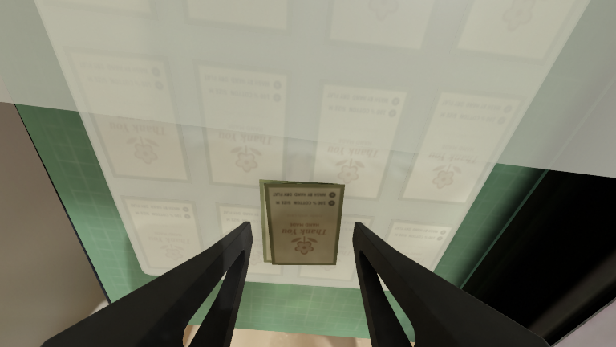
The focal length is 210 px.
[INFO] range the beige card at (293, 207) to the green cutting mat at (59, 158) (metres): 0.133
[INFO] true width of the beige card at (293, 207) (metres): 0.044
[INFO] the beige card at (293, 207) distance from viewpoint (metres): 0.120
